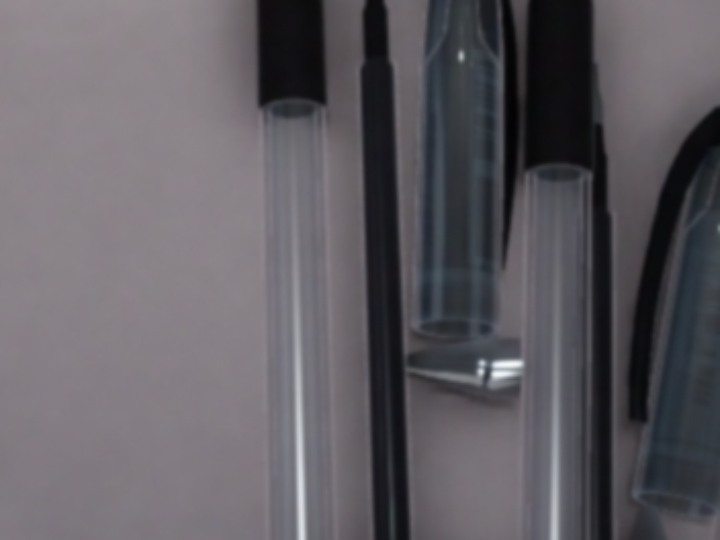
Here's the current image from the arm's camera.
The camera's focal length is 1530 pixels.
Input: How far into the scene is the black ink refill seen at 389,385, counting from the camera?
Output: 206 mm
Input: what depth is the pen cap seen at 688,416 at
Output: 209 mm
Input: Estimate the camera's range to the clear pen barrel seen at 287,103.
Output: 209 mm
Input: What distance is the spot at pixel 299,41 from the camera at?
Output: 211 mm
Input: Can you tell how far the spot at pixel 426,434 is from the camera?
Output: 213 mm
Input: How far is the spot at pixel 93,430 away from the black ink refill seen at 389,385?
Output: 40 mm
Input: Please compute the straight-line distance between the pen cap seen at 688,416 and the clear pen barrel seen at 287,103.
Output: 67 mm
Input: I'd like to know the distance between the spot at pixel 620,342 and the spot at pixel 665,205.
Output: 20 mm
